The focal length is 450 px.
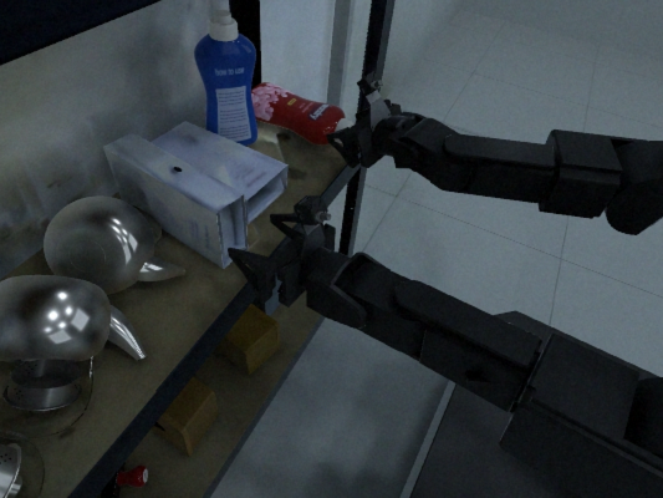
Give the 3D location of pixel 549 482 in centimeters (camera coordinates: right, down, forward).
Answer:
(38.6, 41.4, 80.9)

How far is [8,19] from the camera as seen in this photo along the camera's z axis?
0.761 ft

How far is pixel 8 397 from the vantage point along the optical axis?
0.460 m

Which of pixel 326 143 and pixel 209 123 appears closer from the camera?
pixel 209 123

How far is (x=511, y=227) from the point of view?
5.348ft

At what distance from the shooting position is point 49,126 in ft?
2.112

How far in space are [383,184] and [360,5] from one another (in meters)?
0.612

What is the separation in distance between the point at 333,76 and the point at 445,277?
748mm

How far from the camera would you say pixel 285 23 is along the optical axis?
1126 mm

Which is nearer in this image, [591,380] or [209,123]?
[591,380]

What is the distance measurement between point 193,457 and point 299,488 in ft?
0.859

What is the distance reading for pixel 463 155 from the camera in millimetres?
622

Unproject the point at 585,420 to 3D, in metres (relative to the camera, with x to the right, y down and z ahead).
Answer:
(0.207, 0.139, 0.372)

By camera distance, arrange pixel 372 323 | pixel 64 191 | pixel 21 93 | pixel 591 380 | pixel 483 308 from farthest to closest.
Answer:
pixel 483 308 > pixel 64 191 > pixel 21 93 > pixel 372 323 > pixel 591 380

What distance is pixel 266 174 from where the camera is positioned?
0.724 meters

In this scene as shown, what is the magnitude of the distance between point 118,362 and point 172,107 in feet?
1.715

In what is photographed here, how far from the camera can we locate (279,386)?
100.6 centimetres
